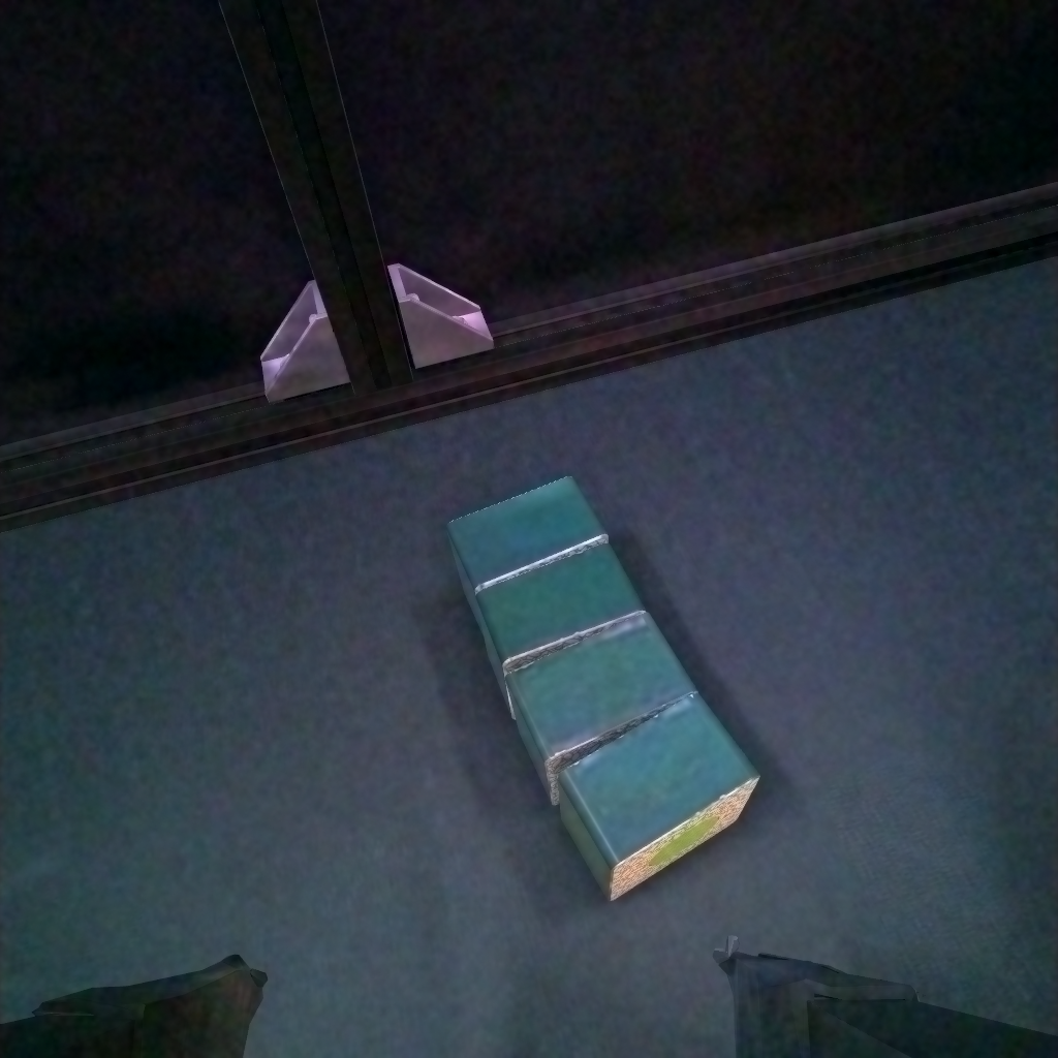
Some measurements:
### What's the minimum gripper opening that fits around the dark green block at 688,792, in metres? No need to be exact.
~0.04 m

